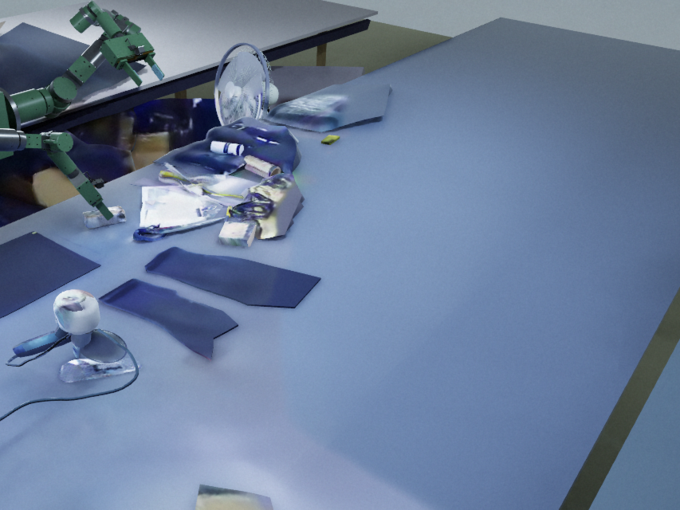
Query: Please report the distance between the lens and the dark flat sheet seen at x=213, y=277. Use m.
Result: about 2.11 m
Query: Figure out whether the blue-grey cloth seen at x=354, y=98 or the spot at pixel x=289, y=362 is nearer the camera.
Result: the spot at pixel x=289, y=362
Query: What depth does the camera see the spot at pixel x=162, y=386 at, in m?
Result: about 1.71 m
Query: Between the spot at pixel x=465, y=473 and the spot at pixel x=290, y=244, which is nearer the lens?
Result: the spot at pixel x=465, y=473
Query: I want to know how far the dark flat sheet seen at x=213, y=277 is from the blue-grey cloth seen at x=354, y=98. Use m.
Result: about 1.54 m
Query: depth check: the spot at pixel x=141, y=355 vs the spot at pixel x=119, y=119, which is farther
Result: the spot at pixel x=119, y=119
Query: Find the depth of the spot at pixel x=248, y=64. Use m.
Result: about 3.26 m
Query: How much distance lies between the spot at pixel x=289, y=362 and the spot at pixel x=248, y=64, point to point, in m?
Result: about 1.82 m
